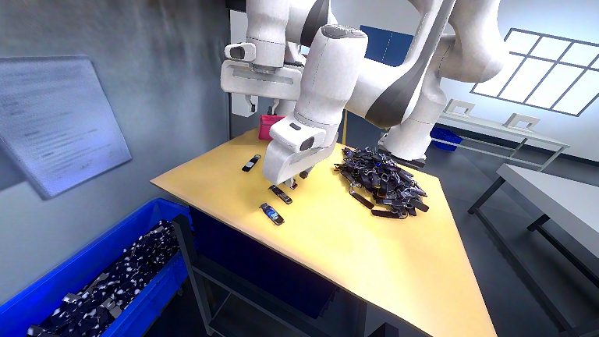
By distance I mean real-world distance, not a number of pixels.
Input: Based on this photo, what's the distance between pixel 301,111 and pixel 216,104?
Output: 90.3 centimeters
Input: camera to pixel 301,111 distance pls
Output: 31.7 centimeters
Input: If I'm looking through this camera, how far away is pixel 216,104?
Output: 104.9 centimeters
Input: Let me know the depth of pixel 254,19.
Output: 37.9 centimeters
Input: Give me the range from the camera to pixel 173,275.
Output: 65.6 centimeters
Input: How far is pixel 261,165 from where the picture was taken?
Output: 53.8 centimeters
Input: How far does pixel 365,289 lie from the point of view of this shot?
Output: 30.9 centimeters
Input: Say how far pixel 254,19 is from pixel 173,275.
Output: 80.2 centimeters
